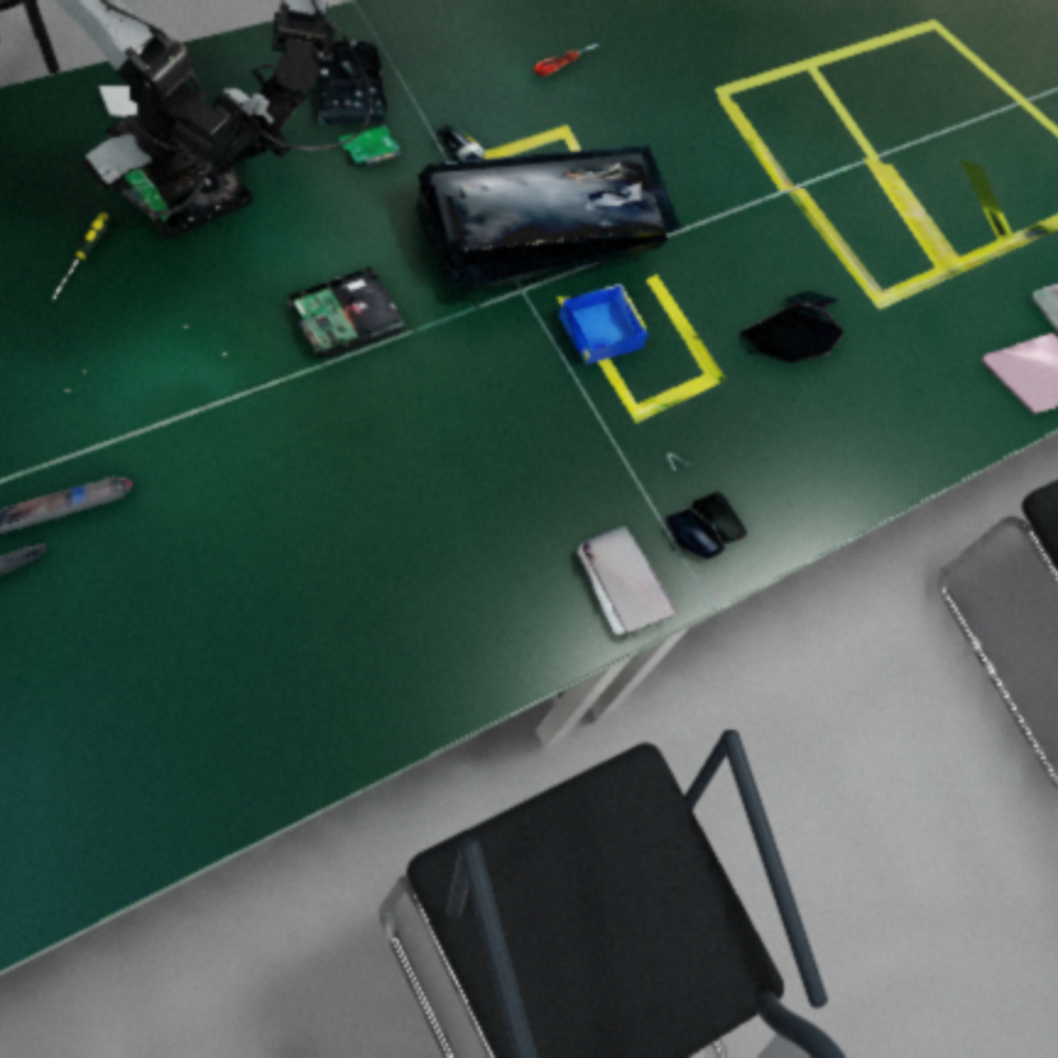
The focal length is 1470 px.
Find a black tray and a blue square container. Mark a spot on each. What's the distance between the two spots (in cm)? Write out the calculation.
Black tray: at (493, 202), depth ≈ 229.8 cm
Blue square container: at (615, 331), depth ≈ 236.1 cm
Offset across the image ≈ 27.1 cm
Depth offset = 236.1 - 229.8 = 6.3 cm
Distance = sqrt(offset across the image^2 + depth offset^2) = sqrt(27.1^2 + 6.3^2) = 27.8 cm
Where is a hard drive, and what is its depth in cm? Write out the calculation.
Pixel: (363, 314)
Edges: (301, 329), (389, 297)
Size in pixels = sqrt((389 - 301)^2 + (329 - 297)^2) = 94 px
Real size ≈ 14.3 cm
Depth = focal length * real size / size in pixels = 1470 * 14.3 / 94 = 223.6 cm
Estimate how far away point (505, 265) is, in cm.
230.2
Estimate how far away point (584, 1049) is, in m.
2.200
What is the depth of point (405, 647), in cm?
205.5
